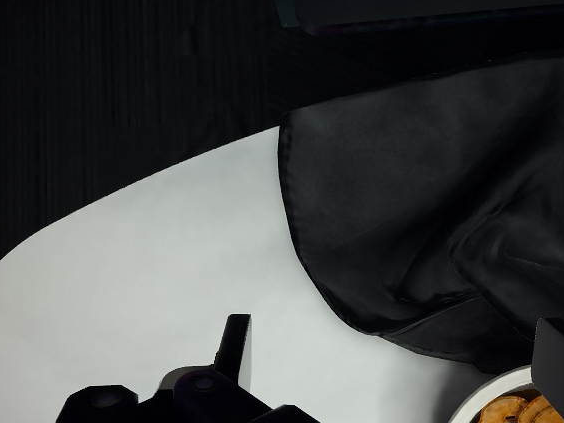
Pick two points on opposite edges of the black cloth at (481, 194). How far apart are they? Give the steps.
Real size ≈ 22.2 cm
Edges: (474, 64), (491, 374)
Apparent size = √((491 − 474)² + (374 − 64)²) = 310 px
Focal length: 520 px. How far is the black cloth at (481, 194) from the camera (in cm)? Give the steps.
Depth = focal length × real size ÷ apparent size = 520 × 22.2 ÷ 310 = 37.2 cm
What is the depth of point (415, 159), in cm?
37.9
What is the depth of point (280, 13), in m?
0.45
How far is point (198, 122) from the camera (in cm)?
116.2
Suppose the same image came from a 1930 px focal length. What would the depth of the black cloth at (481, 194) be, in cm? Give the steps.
Depth = focal length × real size ÷ apparent size = 1930 × 22.2 ÷ 310 = 138.2 cm
